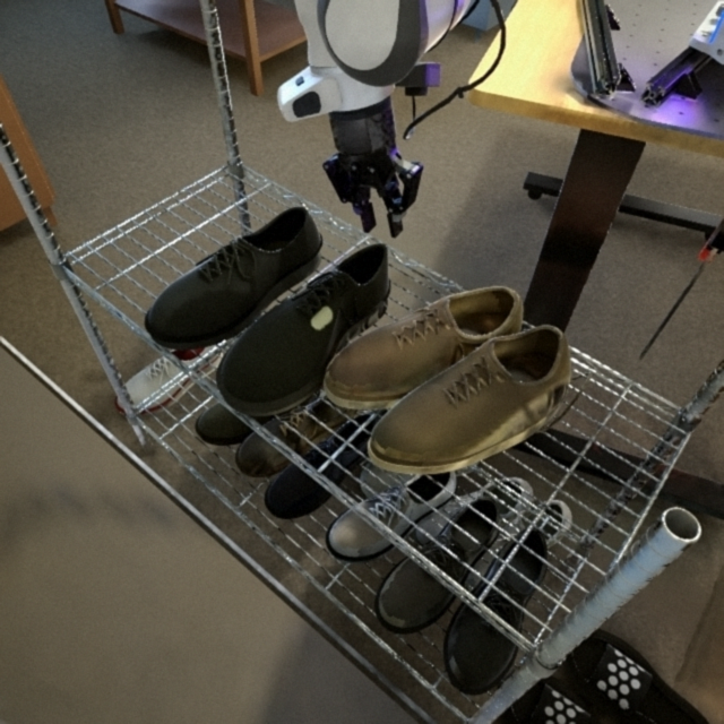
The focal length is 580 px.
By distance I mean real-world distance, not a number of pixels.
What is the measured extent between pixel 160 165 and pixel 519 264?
134.6 cm

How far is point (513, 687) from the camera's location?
26.48 inches

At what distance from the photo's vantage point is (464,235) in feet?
6.306

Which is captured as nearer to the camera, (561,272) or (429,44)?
(429,44)

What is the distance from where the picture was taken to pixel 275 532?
1271 millimetres

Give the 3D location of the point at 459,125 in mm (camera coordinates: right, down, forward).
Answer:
(396, -960, 2369)

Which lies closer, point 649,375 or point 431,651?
point 431,651

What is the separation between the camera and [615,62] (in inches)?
28.89

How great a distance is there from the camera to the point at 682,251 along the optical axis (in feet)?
6.189

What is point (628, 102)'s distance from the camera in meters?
0.722

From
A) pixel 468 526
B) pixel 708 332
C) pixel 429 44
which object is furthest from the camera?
pixel 708 332

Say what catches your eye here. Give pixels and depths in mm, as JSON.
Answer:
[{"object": "dark green shoe", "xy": [282, 347], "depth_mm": 754}, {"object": "brown shoe", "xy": [501, 390], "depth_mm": 693}, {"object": "wire shelf", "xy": [576, 626], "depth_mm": 489}]

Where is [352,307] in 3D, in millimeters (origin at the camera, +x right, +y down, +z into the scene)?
(-13, -76, 808)

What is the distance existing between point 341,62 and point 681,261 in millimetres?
1699

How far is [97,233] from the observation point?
1.903 m

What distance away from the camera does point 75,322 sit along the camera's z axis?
5.422 feet

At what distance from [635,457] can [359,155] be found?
3.318 feet

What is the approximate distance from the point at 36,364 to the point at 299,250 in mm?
1032
